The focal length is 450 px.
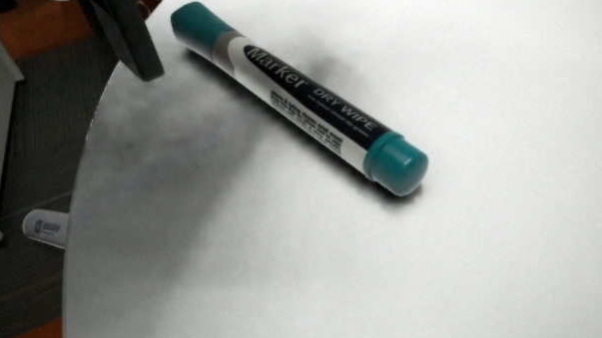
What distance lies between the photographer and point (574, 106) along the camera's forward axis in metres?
0.149

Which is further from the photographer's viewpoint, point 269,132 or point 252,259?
point 269,132

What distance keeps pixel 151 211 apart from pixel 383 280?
7.4cm

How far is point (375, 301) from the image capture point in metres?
0.111

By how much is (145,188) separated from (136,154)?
19 millimetres

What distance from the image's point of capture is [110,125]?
172 millimetres

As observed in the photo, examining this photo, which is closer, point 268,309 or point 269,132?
point 268,309

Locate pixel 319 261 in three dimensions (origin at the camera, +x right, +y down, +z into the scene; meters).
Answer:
(0.005, 0.025, 0.120)

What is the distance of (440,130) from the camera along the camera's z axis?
149 millimetres

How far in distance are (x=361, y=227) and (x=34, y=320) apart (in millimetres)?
1046

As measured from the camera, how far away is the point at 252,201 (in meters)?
0.137

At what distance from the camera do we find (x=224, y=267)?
0.122 meters

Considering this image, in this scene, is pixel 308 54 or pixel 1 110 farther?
pixel 1 110

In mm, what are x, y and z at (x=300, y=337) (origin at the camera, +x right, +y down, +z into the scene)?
(0, 40, 107)

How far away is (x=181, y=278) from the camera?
12.1 cm

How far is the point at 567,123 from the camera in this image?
0.144 m
